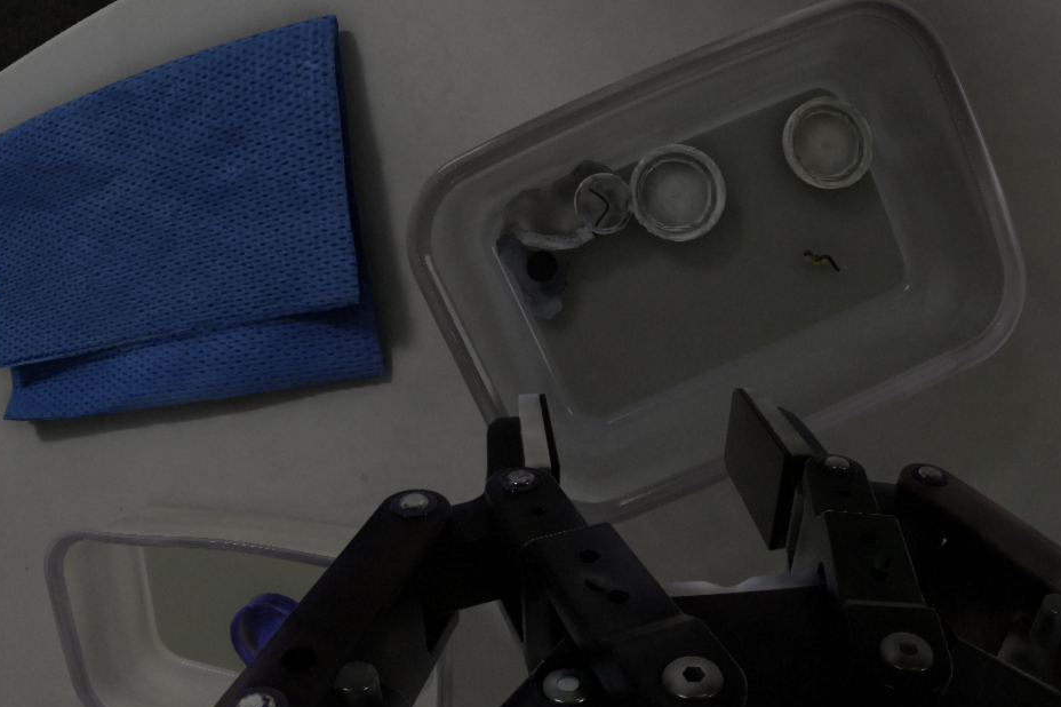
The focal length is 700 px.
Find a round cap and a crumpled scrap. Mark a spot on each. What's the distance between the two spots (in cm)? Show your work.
Round cap: at (663, 195), depth ≈ 22.6 cm
Crumpled scrap: at (595, 188), depth ≈ 21.9 cm
Offset across the image ≈ 2.5 cm
Depth offset = 22.6 − 21.9 = 0.7 cm
Distance = √(offset across the image² + depth offset²) = √(2.5² + 0.7²) = 2.6 cm
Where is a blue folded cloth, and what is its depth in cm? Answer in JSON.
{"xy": [158, 260], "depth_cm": 25.0}
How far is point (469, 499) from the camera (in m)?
0.266
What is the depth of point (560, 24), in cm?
21.8
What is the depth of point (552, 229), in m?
0.225
